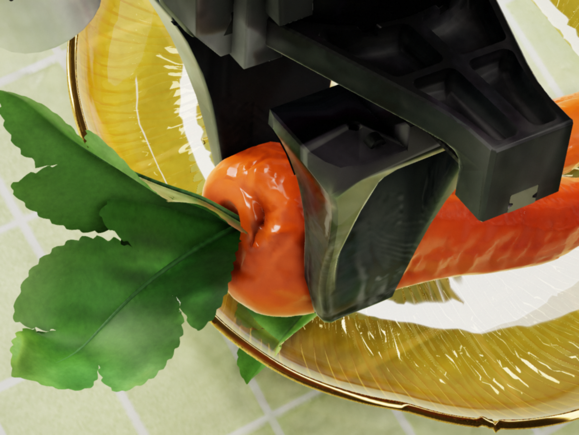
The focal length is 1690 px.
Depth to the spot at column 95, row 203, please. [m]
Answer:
0.401m
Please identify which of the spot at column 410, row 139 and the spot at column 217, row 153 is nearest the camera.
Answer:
the spot at column 410, row 139
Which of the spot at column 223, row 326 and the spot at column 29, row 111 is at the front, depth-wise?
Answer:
the spot at column 29, row 111
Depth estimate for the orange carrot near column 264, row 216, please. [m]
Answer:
0.406m
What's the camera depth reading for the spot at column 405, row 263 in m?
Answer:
0.413m
